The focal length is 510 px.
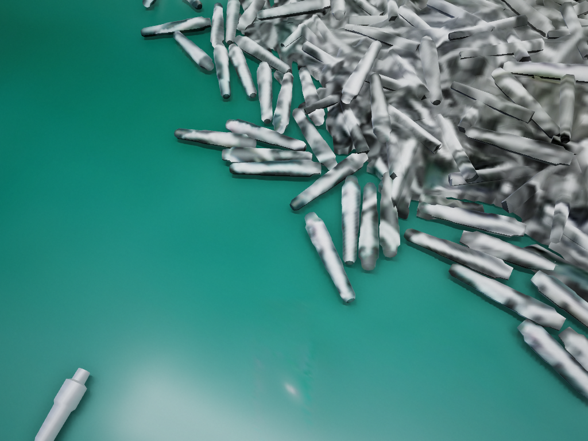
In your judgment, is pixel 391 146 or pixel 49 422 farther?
pixel 391 146

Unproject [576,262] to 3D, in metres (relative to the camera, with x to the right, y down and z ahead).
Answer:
(0.065, 0.010, 0.117)

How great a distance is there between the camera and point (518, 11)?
0.16 metres

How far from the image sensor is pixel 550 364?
105 millimetres

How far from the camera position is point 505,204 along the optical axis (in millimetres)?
123

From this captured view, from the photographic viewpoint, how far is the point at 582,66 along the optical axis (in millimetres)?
134

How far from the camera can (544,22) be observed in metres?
0.15

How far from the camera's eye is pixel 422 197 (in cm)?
13.2

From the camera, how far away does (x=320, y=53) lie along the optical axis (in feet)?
0.54

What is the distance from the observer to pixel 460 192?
0.435 ft

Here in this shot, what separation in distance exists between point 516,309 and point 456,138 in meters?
0.05

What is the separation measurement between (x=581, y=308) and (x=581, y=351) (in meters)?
0.01

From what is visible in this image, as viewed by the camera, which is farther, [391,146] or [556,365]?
[391,146]

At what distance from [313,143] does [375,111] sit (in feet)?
0.06

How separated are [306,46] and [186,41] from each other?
0.144 ft

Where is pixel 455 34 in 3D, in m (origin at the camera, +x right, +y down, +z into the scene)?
(0.047, -0.054, 0.148)
